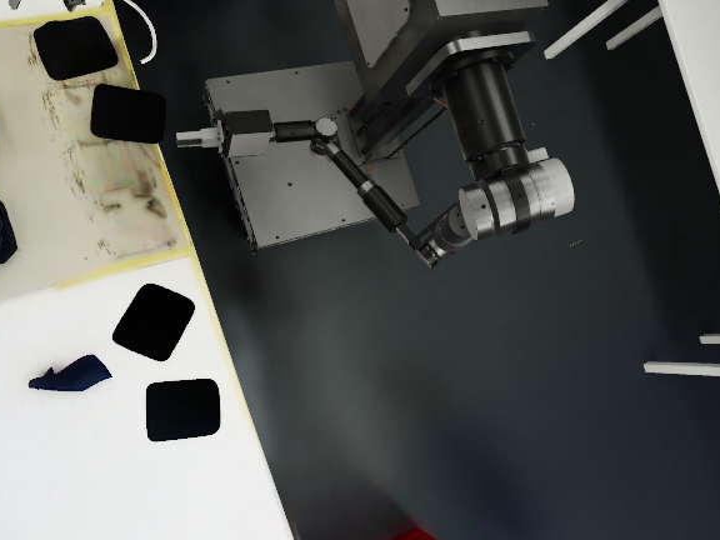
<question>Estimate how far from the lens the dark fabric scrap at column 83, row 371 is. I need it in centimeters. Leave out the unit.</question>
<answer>106.3</answer>
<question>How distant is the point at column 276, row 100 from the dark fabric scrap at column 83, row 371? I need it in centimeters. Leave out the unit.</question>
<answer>95.3</answer>
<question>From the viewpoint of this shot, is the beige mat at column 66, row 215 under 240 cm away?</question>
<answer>Yes.</answer>
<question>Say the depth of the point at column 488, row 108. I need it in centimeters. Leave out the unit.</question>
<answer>75.3</answer>
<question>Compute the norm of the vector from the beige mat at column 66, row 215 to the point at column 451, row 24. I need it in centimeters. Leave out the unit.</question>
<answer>80.8</answer>
